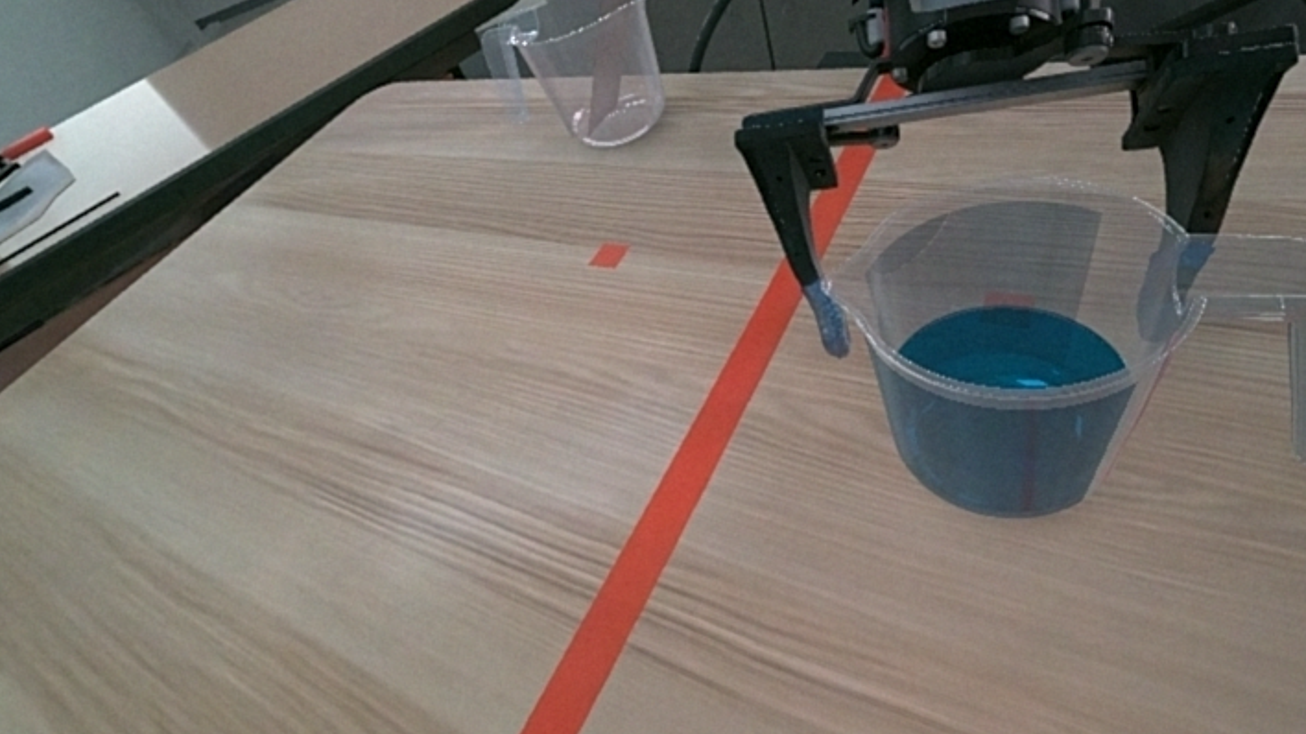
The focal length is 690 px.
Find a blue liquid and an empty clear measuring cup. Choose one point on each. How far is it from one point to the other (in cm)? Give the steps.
Blue liquid: at (1068, 338), depth ≈ 24.4 cm
Empty clear measuring cup: at (583, 56), depth ≈ 43.3 cm
Difference in the image plane ≈ 26.6 cm
Depth difference = 43.3 - 24.4 = 18.9 cm
Straight-line distance = sqrt(difference in the image plane^2 + depth difference^2) = sqrt(26.6^2 + 18.9^2) = 32.6 cm
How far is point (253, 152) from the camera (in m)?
0.710
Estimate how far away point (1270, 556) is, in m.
0.214
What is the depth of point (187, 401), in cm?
43.5
